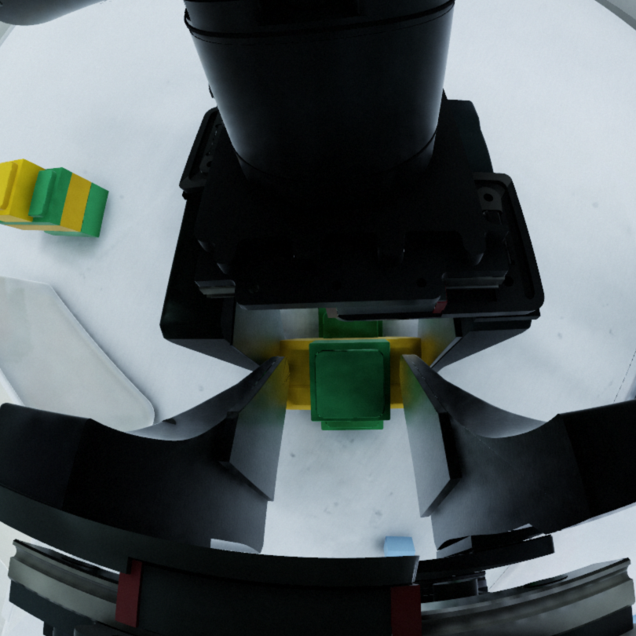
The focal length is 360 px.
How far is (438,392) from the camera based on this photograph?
9.8 centimetres

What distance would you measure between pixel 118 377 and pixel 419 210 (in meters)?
0.189

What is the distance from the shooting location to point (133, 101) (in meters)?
0.204

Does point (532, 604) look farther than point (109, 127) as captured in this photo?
No

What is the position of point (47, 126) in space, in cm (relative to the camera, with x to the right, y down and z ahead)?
(-22.8, -15.5, 21.3)

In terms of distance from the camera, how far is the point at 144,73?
20.4cm

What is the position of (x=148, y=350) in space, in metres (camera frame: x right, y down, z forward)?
(-0.102, 0.020, 0.202)

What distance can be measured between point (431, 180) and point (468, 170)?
0.038ft

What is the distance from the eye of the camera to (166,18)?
0.203 m

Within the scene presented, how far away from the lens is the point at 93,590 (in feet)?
0.098

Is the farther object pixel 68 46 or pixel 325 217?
pixel 68 46

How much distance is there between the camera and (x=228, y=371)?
0.197 metres

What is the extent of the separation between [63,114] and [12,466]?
0.305 m

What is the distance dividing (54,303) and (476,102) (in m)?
0.295

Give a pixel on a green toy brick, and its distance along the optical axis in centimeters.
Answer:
[358, 384], 13.7 centimeters

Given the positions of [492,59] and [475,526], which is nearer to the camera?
[475,526]

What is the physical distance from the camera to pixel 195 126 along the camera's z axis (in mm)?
199

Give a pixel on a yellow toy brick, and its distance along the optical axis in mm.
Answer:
(16, 177), 140 mm

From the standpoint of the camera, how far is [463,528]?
7.1 cm
